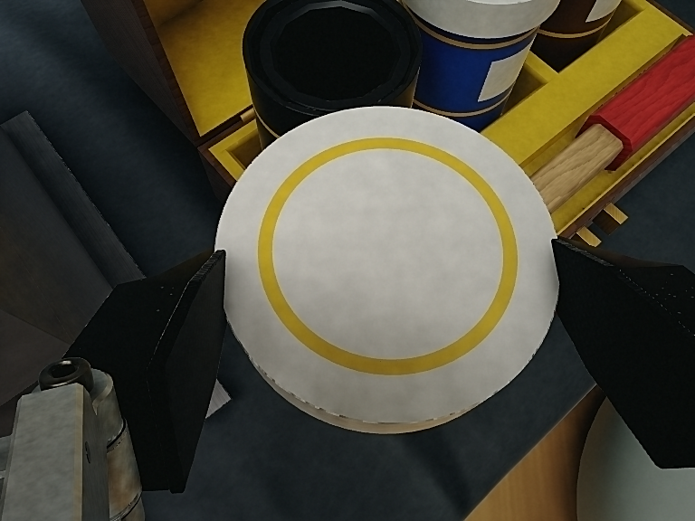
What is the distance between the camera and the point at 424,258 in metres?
0.115

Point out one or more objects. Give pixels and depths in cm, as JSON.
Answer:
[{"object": "cap", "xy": [378, 269], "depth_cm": 11.4}, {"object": "stick", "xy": [644, 112], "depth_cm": 26.3}]

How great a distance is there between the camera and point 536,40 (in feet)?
0.970

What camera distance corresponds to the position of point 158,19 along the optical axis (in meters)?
0.298

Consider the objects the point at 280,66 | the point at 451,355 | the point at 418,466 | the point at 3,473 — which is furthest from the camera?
the point at 418,466

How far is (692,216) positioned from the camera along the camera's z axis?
1.060ft

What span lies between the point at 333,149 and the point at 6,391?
0.090 meters

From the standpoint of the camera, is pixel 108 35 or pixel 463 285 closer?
pixel 463 285

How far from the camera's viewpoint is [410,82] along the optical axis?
0.629 ft

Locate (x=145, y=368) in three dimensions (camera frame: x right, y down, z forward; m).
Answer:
(-0.026, 0.014, 0.071)

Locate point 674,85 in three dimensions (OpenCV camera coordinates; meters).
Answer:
(0.159, -0.085, 0.270)

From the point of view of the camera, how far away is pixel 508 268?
11.4 cm

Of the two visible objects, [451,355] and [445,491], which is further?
[445,491]

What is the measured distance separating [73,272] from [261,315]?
5.34 inches

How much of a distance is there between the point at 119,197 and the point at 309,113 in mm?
174

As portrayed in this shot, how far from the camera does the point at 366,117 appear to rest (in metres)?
0.129

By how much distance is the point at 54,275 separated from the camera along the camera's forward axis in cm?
18.0

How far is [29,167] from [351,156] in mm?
250
